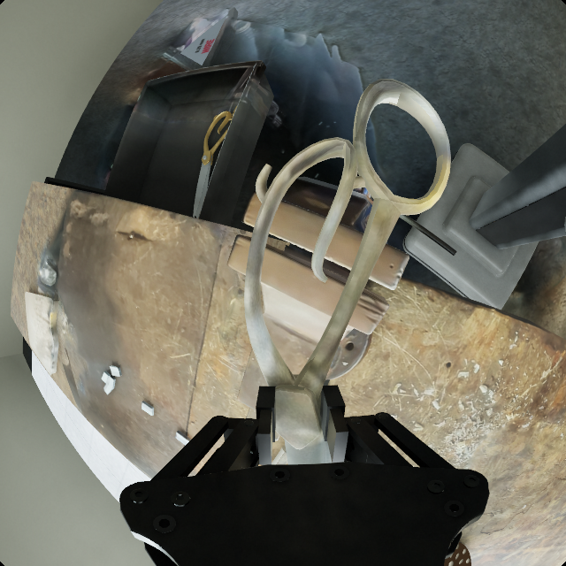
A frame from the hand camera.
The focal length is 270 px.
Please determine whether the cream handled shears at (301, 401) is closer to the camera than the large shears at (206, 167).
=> Yes
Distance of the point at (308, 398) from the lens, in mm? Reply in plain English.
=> From where the picture was taken, the point at (308, 398) is about 104 mm away.
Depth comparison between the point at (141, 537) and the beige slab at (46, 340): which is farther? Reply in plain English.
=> Ranking the point at (141, 537) and the beige slab at (46, 340) by depth, the farther comes out as the beige slab at (46, 340).
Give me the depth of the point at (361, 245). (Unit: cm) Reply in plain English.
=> The estimated depth of the point at (361, 245) from the camera is 9.7 cm.
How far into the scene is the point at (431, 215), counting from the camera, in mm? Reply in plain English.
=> The point at (431, 215) has a depth from the camera of 902 mm.
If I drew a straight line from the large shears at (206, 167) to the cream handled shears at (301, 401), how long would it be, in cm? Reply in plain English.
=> A straight line from the large shears at (206, 167) to the cream handled shears at (301, 401) would be 53.0 cm long.
